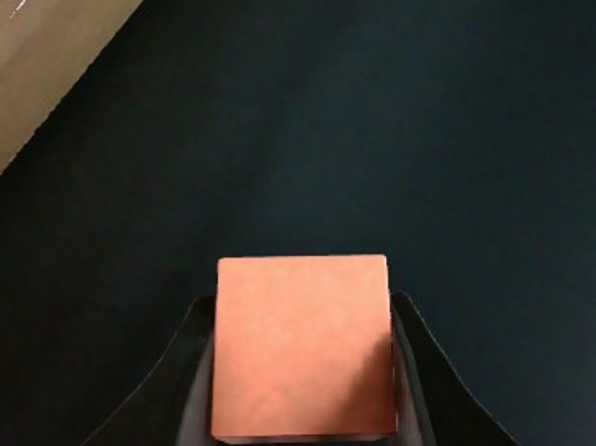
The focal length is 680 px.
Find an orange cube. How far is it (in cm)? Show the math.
Position in the image: (312, 334)
Opposite edges: (299, 256), (304, 442)
Apparent size = √((304 − 299)² + (442 − 256)²) = 186 px
Physical size ≈ 3.5 cm
Depth = focal length × physical size ÷ apparent size = 680 × 3.5 ÷ 186 = 12.8 cm
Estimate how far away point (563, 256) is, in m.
0.206
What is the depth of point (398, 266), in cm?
20.4
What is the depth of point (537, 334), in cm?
19.5
